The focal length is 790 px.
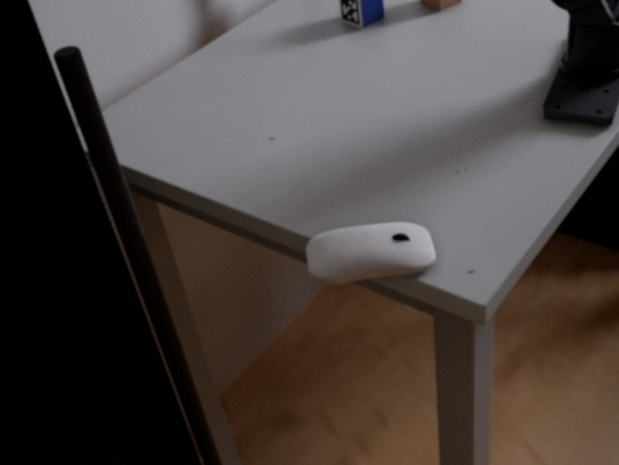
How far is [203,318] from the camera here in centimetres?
138.9

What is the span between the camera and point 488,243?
661 mm

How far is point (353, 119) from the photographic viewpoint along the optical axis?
2.748 ft

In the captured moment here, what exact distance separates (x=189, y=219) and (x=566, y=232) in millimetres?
873

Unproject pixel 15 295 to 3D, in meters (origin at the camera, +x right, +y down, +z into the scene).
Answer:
(-0.258, 0.055, 0.701)

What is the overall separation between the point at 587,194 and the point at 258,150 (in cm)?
100.2

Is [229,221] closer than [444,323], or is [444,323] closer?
[444,323]

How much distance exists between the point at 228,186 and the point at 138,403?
0.280 meters

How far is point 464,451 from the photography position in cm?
78.0

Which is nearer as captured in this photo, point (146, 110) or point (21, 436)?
point (21, 436)

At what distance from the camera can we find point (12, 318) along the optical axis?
2.317 feet

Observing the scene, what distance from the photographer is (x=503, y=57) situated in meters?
0.899

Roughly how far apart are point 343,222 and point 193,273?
667 millimetres

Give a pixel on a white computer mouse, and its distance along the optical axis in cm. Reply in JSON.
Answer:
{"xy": [373, 256], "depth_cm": 63.8}

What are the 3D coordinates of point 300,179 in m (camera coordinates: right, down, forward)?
(-0.008, -0.051, 0.766)

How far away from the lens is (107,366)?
2.698 ft

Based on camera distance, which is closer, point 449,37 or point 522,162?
point 522,162

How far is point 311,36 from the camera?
1001mm
